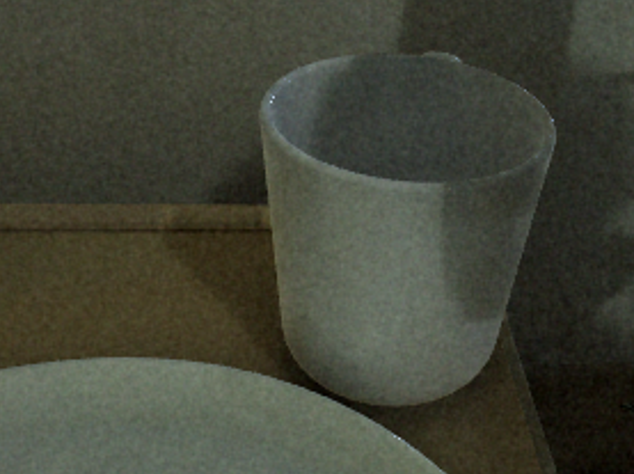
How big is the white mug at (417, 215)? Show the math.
Physical size ≈ 12.3 cm
Endpoints: (400, 54), (437, 400)
Size in pixels = √((437 − 400)² + (400 − 54)²) = 348 px
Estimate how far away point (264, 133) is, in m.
0.21
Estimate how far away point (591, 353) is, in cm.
58.6
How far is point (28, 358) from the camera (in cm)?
26.3
